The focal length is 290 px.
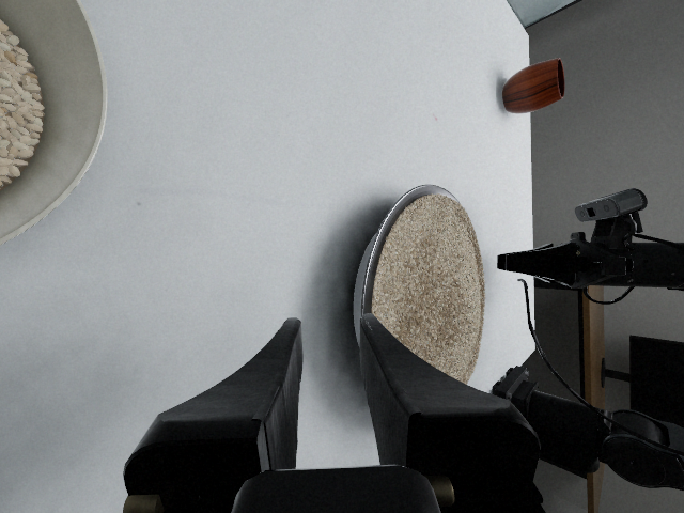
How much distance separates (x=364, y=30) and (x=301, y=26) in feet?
0.268

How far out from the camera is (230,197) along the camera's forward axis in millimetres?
178

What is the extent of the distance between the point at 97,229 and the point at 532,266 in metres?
0.452

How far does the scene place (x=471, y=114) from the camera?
1.455 feet

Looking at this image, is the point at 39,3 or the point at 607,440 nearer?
the point at 39,3

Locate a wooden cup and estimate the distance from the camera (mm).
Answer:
(517, 97), 515 mm

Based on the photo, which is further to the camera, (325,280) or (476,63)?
(476,63)

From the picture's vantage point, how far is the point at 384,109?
0.952ft

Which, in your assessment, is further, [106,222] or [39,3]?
[106,222]

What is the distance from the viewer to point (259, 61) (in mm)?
192

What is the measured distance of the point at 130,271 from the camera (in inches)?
5.54

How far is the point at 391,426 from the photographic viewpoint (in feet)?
0.233

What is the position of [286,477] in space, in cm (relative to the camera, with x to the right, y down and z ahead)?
(-0.6, 2.3, 2.9)

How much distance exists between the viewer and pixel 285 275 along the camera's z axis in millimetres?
207

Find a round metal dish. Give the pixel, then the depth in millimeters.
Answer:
[364,295], 212 millimeters

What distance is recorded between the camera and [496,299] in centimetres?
51.9

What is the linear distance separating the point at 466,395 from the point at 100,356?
16.0 cm

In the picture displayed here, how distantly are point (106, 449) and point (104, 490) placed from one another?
1.9 cm

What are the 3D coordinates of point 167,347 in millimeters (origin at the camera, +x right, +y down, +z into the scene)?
(-97, 50, 152)
